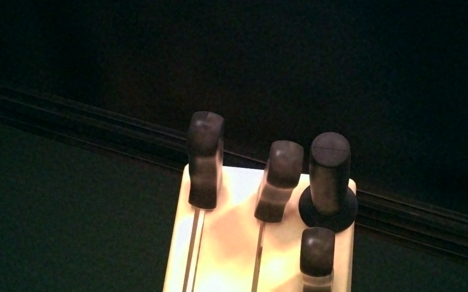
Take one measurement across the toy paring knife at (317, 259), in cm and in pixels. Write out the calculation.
True size ≈ 1.2 cm
Opposite edges: (299, 259), (333, 260)
Size in the image = √((333 − 299)² + (260 − 259)²) = 34 px
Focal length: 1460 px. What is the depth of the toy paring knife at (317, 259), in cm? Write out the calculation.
Depth = focal length × true size / size in the image = 1460 × 1.2 / 34 = 51.5 cm
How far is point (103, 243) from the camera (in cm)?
78.2
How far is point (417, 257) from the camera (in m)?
0.782
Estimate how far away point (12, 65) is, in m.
0.901
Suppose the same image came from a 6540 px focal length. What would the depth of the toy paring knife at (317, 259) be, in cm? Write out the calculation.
Depth = focal length × true size / size in the image = 6540 × 1.2 / 34 = 230.8 cm
